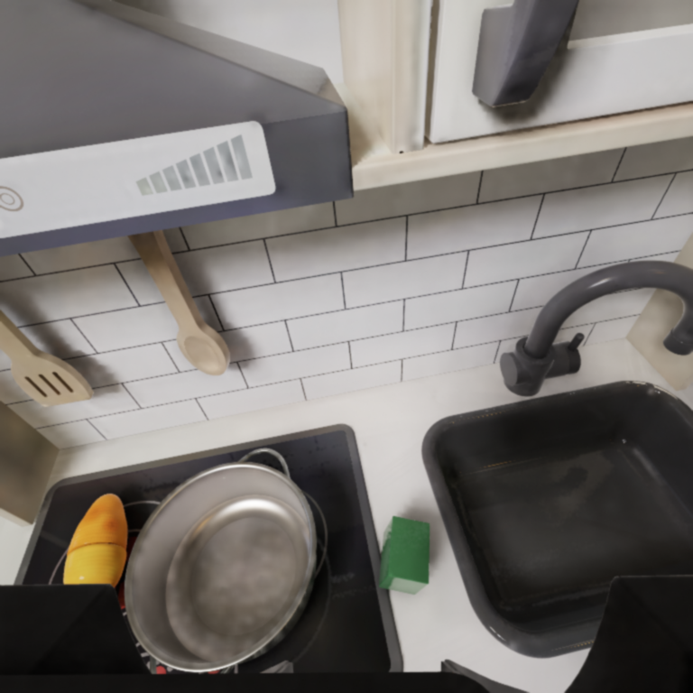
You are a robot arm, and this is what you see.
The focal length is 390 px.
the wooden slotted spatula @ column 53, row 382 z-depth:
29.0 centimeters
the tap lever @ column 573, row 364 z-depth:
35.7 centimeters
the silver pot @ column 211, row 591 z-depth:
28.2 centimeters
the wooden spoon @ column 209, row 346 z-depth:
28.8 centimeters
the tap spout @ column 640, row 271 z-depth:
27.6 centimeters
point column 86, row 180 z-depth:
12.3 centimeters
